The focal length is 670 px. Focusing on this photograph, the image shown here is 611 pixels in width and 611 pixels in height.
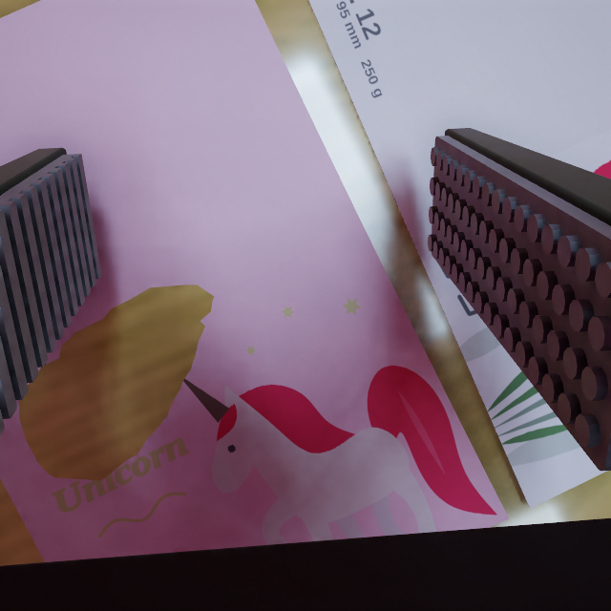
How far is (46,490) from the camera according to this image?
0.15 meters

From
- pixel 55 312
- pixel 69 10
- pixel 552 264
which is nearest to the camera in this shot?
pixel 552 264

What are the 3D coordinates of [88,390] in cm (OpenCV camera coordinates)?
(-4.7, 1.9, 14.5)

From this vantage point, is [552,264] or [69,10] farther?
[69,10]

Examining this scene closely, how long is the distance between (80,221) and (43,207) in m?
0.02

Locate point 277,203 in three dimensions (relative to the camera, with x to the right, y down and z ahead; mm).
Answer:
(-6, -22, 144)

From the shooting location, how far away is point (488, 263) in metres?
0.09

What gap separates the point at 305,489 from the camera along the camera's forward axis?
0.15 meters

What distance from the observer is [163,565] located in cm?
2.4

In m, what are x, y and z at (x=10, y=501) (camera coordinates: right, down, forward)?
(-0.064, 0.043, 0.145)

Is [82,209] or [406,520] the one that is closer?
[82,209]

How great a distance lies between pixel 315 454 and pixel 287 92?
0.08 metres

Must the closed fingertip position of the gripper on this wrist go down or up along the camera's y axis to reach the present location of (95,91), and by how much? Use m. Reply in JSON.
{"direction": "up", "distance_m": 0.026}

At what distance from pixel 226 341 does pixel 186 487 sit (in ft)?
0.11

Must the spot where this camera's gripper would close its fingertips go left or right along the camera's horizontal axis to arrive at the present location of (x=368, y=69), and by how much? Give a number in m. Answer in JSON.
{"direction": "right", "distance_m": 0.022}

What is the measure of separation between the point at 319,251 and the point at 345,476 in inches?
1.95

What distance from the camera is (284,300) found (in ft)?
0.48

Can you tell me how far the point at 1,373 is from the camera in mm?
74

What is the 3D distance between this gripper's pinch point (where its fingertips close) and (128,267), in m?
0.04

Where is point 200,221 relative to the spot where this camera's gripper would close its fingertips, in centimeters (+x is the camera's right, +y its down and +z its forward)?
(-1.5, 0.1, 2.2)

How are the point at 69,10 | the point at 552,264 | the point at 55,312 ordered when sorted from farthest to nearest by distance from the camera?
the point at 69,10 > the point at 55,312 > the point at 552,264

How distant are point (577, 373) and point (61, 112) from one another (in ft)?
0.39

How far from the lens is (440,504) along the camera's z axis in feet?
0.47

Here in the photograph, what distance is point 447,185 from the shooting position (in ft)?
0.36

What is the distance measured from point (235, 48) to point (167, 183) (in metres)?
0.03

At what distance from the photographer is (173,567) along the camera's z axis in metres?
0.02
